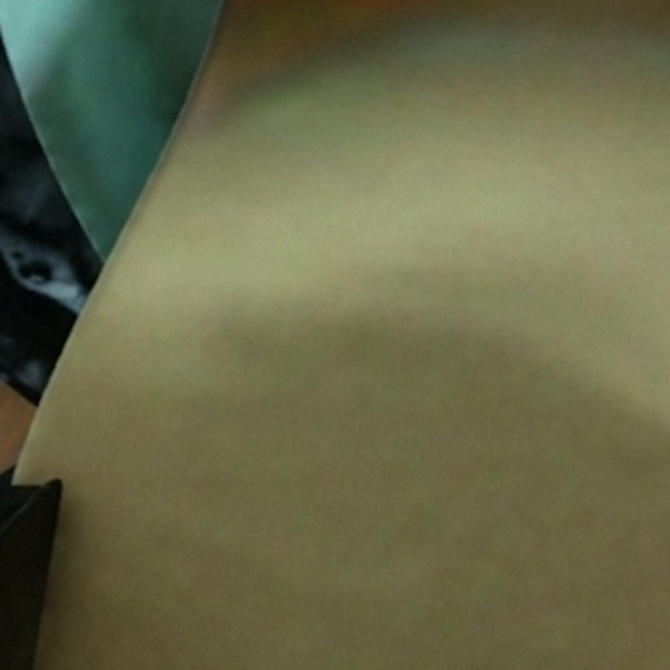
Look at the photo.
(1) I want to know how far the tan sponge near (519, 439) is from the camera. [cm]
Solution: 7.3cm
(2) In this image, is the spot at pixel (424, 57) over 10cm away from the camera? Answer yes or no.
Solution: No
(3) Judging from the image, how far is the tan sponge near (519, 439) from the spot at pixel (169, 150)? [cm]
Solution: 3.7cm
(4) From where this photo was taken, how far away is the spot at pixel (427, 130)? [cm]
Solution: 7.8cm
